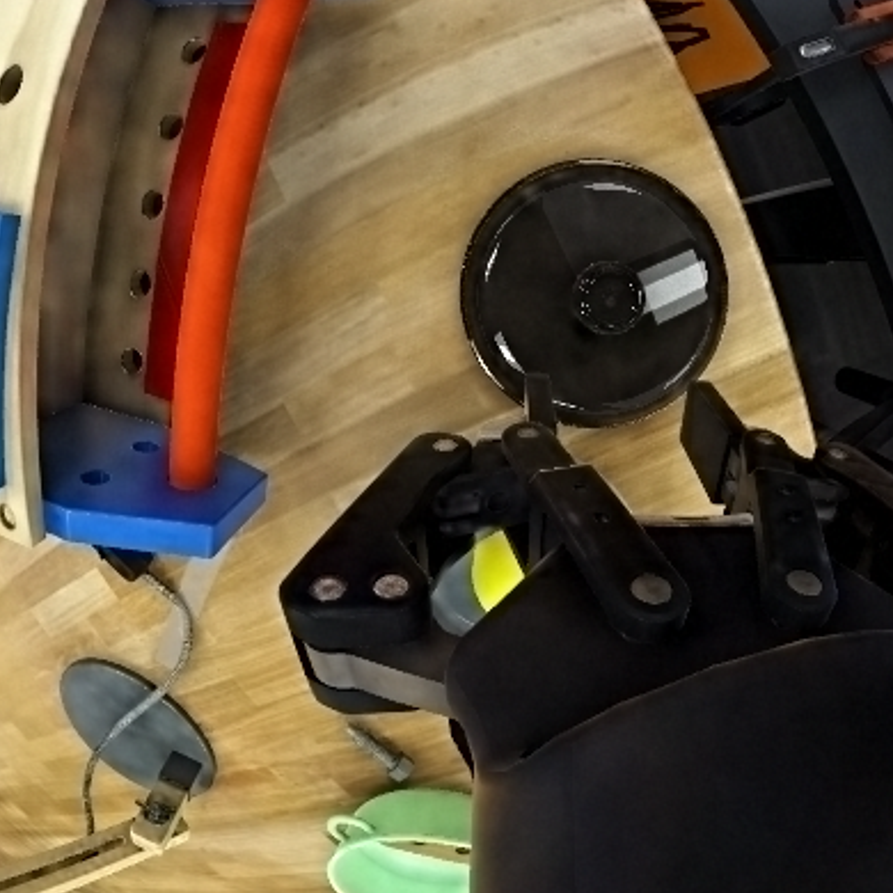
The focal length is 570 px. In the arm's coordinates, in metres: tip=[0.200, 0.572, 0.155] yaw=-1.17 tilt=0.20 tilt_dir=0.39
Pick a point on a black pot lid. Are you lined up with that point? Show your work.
Black pot lid: at (575, 301)
Spot straight below the gripper: (586, 365)
Gap right in the image ≈ -0.008 m
Gap up in the image ≈ 0.028 m
Image right, in the arm's axes = (cos(yaw), sin(yaw)) = (cos(-1.17), sin(-1.17)) = (0.390, -0.921)
Image up, in the arm's axes = (-sin(yaw), cos(yaw)) = (0.921, 0.390)
Move = gap right × image right + gap up × image up = -0.008 × (0.390, -0.921) + 0.028 × (0.921, 0.390) = (0.023, 0.018) m
New position = tip + move = (0.200, 0.572) + (0.023, 0.018) = (0.223, 0.590) m
Length of the move = √(0.023² + 0.018²) = 0.029 m
Lined up (within 0.02 m)? 0.029 ≥ 0.02, so no
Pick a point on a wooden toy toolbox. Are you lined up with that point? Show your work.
Wooden toy toolbox: at (97, 129)
Spot straight below the gripper: (586, 365)
Gap right in the image ≈ -0.235 m
Gap up in the image ≈ 0.125 m
Image right, in the arm's axes = (cos(yaw), sin(yaw)) = (cos(-1.17), sin(-1.17)) = (0.390, -0.921)
Image up, in the arm's axes = (-sin(yaw), cos(yaw)) = (0.921, 0.390)
Move = gap right × image right + gap up × image up = -0.235 × (0.390, -0.921) + 0.125 × (0.921, 0.390) = (0.023, 0.265) m
New position = tip + move = (0.200, 0.572) + (0.023, 0.265) = (0.223, 0.837) m
Length of the move = √(0.023² + 0.265²) = 0.266 m
Lined up (within 0.02 m)? 0.266 ≥ 0.02, so no
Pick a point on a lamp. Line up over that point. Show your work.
Lamp: at (177, 768)
Spot straight below the gripper: (586, 365)
Gap right in the image ≈ -0.278 m
Gap up in the image ≈ -0.290 m
Image right, in the arm's axes = (cos(yaw), sin(yaw)) = (cos(-1.17), sin(-1.17)) = (0.390, -0.921)
Image up, in the arm's axes = (-sin(yaw), cos(yaw)) = (0.921, 0.390)
Move = gap right × image right + gap up × image up = -0.278 × (0.390, -0.921) + (-0.290) × (0.921, 0.390) = (-0.376, 0.143) m
New position = tip + move = (0.200, 0.572) + (-0.376, 0.143) = (-0.176, 0.715) m
Length of the move = √((-0.376)² + 0.143²) = 0.402 m
Lined up before the move (within 0.02 m)? 0.402 ≥ 0.02, so no
